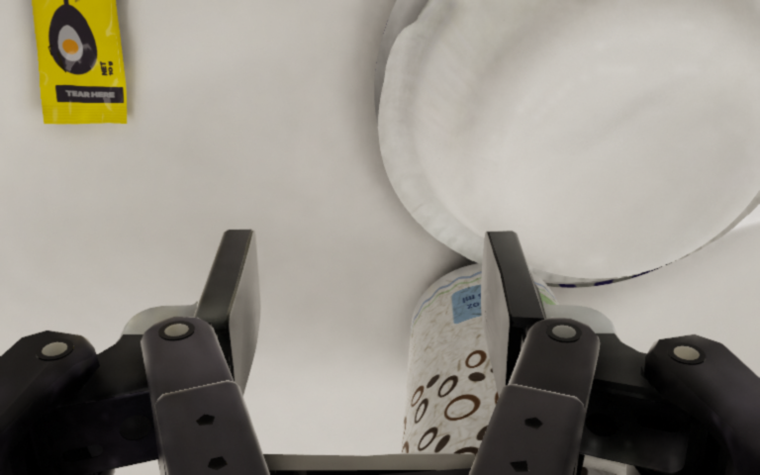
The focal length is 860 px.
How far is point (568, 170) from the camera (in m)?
0.268
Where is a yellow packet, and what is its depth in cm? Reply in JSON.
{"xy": [92, 27], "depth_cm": 28.0}
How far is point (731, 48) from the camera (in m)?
0.247
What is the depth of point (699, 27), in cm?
24.4
